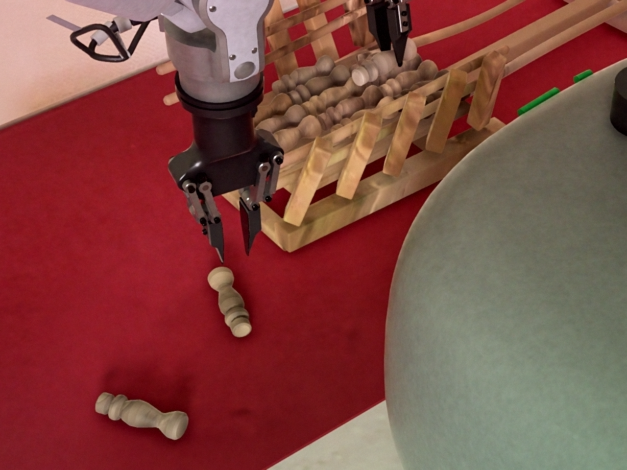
Operator: What distance is there between the wooden cart at (361, 200) and the turned wooden spindle at (234, 300)? Measure in millimeters. Don't use digits.
Robot: one hundred seventy-three millimetres
Operator: Which one is closer up, the wooden cart at (361, 200) or the surface at (257, 170)?
Robot: the surface at (257, 170)
Operator: Distance of the turned wooden spindle at (234, 300) from the lens? Measure in millimeters. Don't use digits.
Robot: one thousand one hundred seventy-nine millimetres
Operator: does the surface at (605, 81) sit further than 1800 millimetres away from the lens
(Y/N)
Robot: N
Operator: How much distance separates the camera from the surface at (440, 140)? Measure in millimeters. Don't use digits.
Robot: one thousand two hundred ninety-two millimetres
Operator: Let me know the depth of the surface at (284, 236). Measure in millimeters. Don't use digits.
Robot: one thousand two hundred forty-two millimetres
Operator: The surface at (251, 202) and the surface at (496, 211): which is further from the camera?
Robot: the surface at (251, 202)
